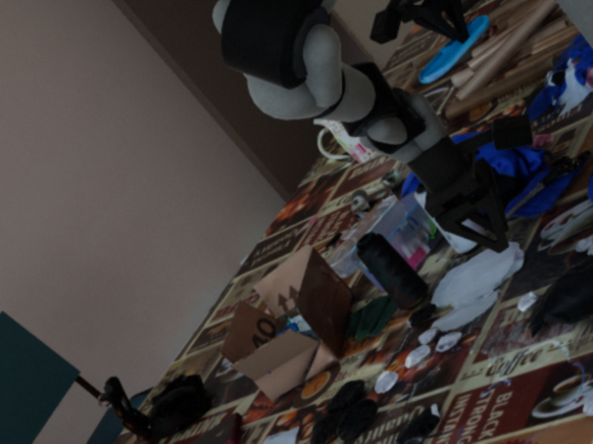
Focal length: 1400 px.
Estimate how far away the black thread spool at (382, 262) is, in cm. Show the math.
Physical span ≈ 11.3 cm
Endpoints: (360, 237), (420, 304)
Span in the image = sqrt((420 - 360)^2 + (304 - 237)^2) = 90 px
Distance = focal length * physical span / span in the image = 1400 * 11.3 / 90 = 175.8 cm
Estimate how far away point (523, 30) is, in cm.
227.8
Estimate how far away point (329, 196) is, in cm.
244.6
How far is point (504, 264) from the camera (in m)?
1.685
